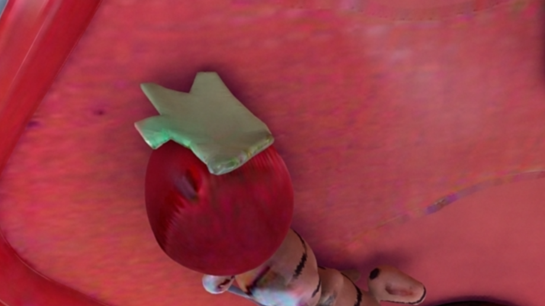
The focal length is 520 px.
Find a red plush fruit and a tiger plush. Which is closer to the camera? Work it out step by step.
Red plush fruit: pixel (195, 156), depth ≈ 13.4 cm
Tiger plush: pixel (292, 303), depth ≈ 17.6 cm
Depths: 13.4 < 17.6
Answer: red plush fruit
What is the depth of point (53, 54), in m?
0.148
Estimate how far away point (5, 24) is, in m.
0.134
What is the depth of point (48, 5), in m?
0.132
